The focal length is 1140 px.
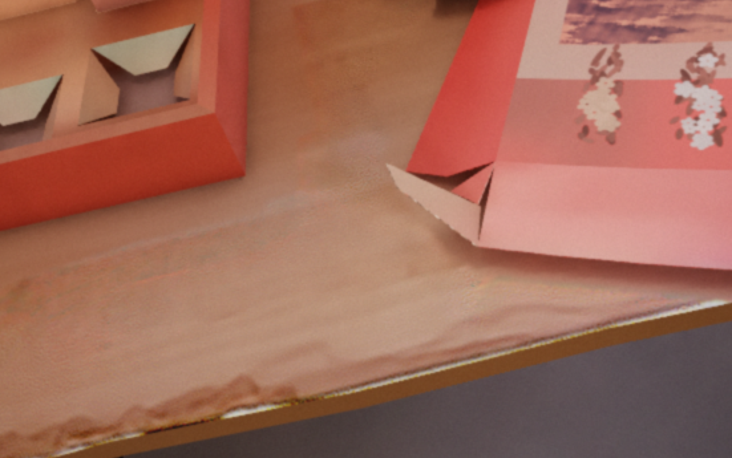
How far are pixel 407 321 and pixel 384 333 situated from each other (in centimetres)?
1.5

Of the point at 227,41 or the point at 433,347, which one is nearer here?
the point at 433,347

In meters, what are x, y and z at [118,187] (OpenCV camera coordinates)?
(-0.171, -0.029, 0.790)

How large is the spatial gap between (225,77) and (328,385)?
0.24 m

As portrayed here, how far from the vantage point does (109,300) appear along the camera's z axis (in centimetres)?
74.7

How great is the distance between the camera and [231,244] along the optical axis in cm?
75.2

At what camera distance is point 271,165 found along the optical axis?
790mm

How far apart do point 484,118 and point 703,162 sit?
14.9 cm

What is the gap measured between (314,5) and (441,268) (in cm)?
29.2

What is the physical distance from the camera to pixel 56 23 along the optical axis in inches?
35.62

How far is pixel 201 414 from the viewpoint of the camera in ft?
2.20

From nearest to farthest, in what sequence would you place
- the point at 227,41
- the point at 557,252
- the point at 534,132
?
the point at 557,252 → the point at 534,132 → the point at 227,41

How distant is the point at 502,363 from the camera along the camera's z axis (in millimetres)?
652

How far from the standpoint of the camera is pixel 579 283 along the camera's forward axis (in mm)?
664

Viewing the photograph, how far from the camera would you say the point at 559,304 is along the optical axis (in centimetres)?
65.9

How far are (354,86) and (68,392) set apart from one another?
29.3 cm

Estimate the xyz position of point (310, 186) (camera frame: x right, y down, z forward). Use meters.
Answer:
(-0.038, -0.029, 0.768)

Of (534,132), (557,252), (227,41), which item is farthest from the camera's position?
(227,41)

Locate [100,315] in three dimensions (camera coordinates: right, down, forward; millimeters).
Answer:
(-173, 56, 741)

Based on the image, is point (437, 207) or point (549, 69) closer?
point (437, 207)

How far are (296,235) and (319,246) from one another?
0.065 ft

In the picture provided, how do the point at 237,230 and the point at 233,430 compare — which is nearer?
the point at 233,430

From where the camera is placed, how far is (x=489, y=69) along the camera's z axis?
0.78m
